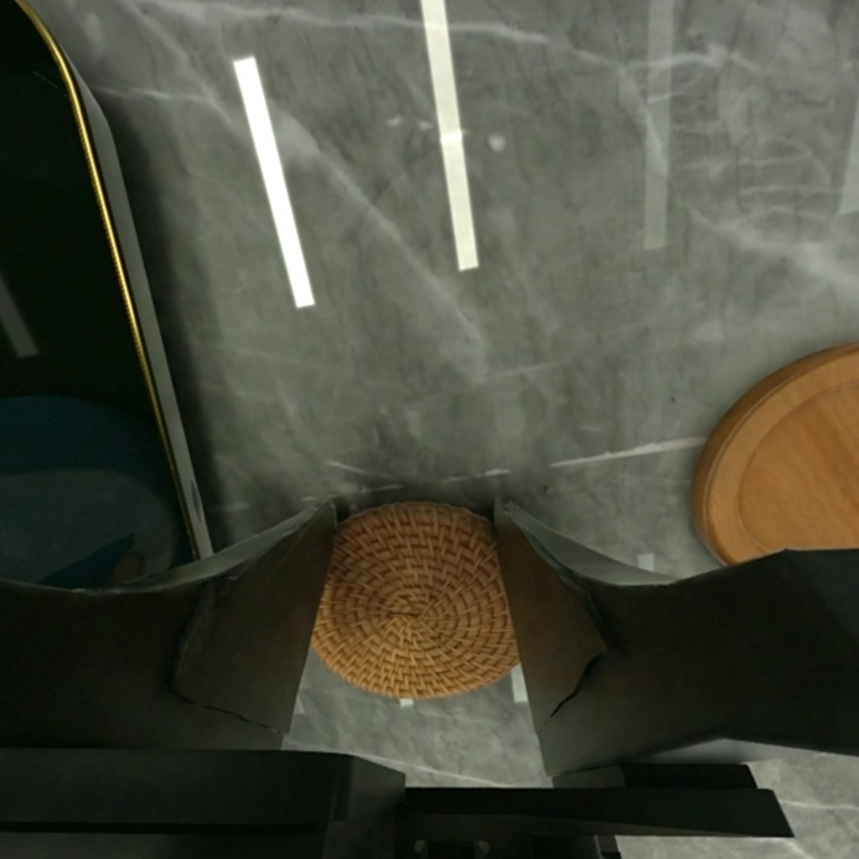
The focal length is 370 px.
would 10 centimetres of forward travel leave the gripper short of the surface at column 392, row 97 No.
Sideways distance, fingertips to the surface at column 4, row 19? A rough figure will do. 10 centimetres to the left.
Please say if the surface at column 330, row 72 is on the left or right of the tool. Left.
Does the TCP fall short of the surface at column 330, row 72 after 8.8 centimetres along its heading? No.
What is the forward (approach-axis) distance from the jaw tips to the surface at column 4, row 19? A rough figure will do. 6 centimetres.
